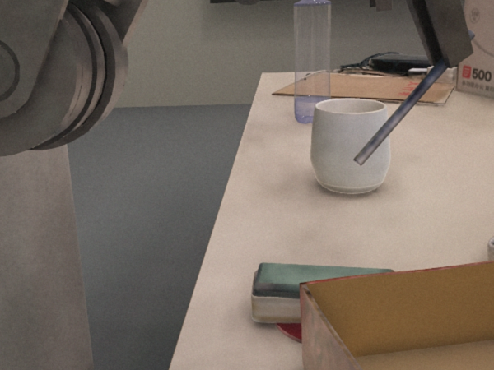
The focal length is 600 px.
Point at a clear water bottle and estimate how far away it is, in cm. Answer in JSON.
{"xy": [309, 92], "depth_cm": 103.6}
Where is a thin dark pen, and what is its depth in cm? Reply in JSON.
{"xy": [360, 157], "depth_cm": 45.1}
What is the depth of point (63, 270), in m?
0.742
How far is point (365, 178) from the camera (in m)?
0.703
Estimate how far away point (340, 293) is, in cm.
39.6
